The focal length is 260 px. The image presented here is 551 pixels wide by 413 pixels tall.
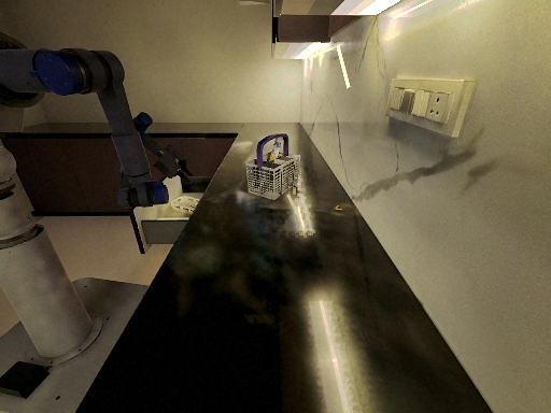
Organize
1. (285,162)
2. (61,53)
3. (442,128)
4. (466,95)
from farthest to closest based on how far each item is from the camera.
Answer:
(285,162)
(61,53)
(442,128)
(466,95)

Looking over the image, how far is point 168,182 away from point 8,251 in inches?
26.49

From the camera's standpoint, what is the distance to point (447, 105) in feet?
1.399

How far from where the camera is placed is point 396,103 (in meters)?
0.598

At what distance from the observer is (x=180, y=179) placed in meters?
1.517

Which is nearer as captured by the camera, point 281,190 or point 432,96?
point 432,96

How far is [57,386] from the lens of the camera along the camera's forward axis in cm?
88.6

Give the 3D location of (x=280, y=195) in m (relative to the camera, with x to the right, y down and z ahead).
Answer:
(0.019, -0.045, 1.011)

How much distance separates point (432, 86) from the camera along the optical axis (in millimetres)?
470

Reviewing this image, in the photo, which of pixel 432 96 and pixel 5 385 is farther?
pixel 5 385

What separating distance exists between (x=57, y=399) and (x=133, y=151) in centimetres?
88.0

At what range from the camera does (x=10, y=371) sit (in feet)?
2.927

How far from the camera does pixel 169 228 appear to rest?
106.6 cm

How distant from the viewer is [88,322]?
3.468 feet

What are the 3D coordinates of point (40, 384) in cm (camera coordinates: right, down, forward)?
(-82.1, 62.2, 89.2)

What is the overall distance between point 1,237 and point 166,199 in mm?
478

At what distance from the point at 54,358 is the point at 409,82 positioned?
146.2cm
